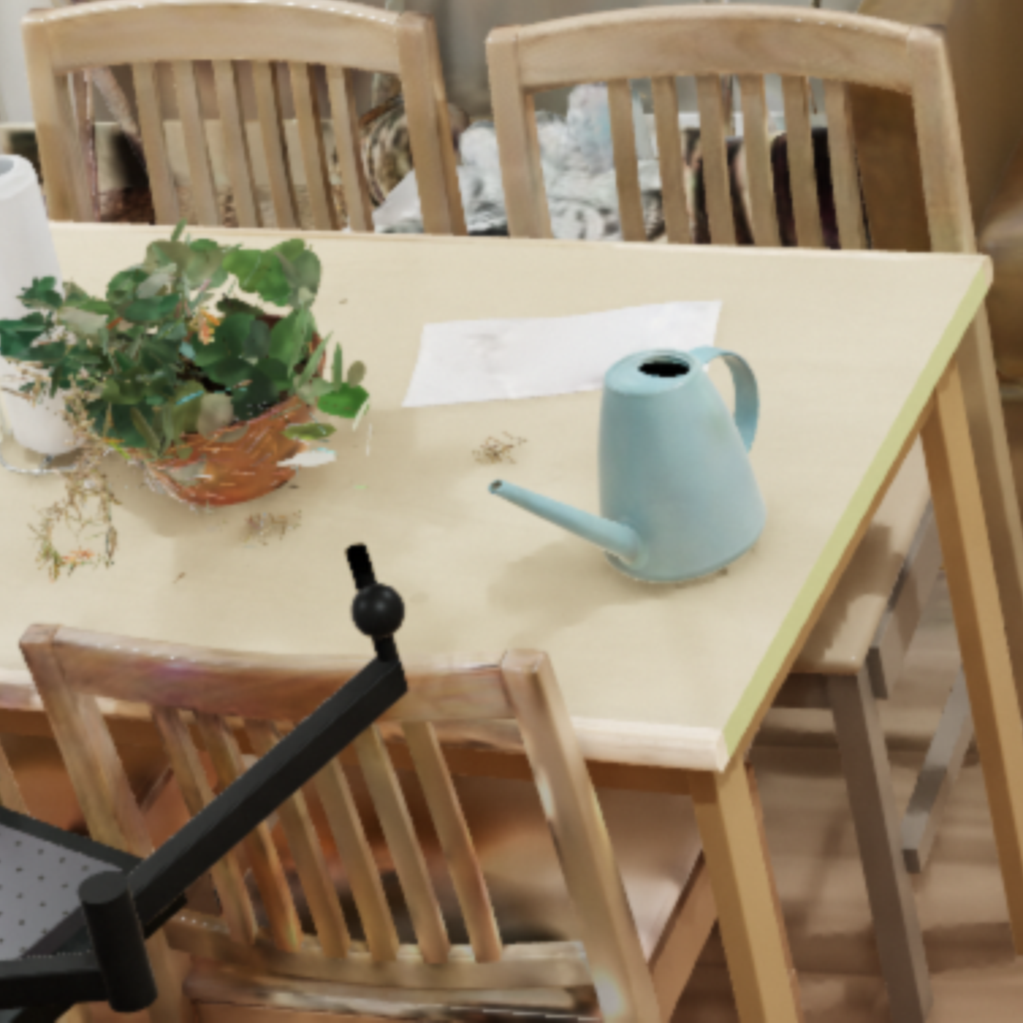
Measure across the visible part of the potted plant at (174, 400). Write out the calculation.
Real size ≈ 22.8 cm
Edge pixels: (123, 271), (217, 507)
Size in pixels = sqrt((217 - 123)^2 + (507 - 271)^2) = 254 px
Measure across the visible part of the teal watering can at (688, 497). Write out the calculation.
Real size ≈ 17.5 cm
Edge pixels: (600, 406), (743, 553)
Size in pixels = sqrt((743 - 600)^2 + (553 - 406)^2) = 205 px
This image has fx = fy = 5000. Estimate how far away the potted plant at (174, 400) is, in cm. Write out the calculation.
Depth = focal length * real size / size in pixels = 5000 * 22.8 / 254 = 448.8 cm
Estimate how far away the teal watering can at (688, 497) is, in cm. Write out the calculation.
Depth = focal length * real size / size in pixels = 5000 * 17.5 / 205 = 426.8 cm
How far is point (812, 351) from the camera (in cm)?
448.7
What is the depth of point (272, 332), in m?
4.51
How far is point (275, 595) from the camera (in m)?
4.33
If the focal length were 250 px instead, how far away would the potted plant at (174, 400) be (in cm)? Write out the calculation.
Depth = focal length * real size / size in pixels = 250 * 22.8 / 254 = 22.4 cm
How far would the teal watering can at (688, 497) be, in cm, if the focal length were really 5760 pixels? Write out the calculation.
Depth = focal length * real size / size in pixels = 5760 * 17.5 / 205 = 491.7 cm
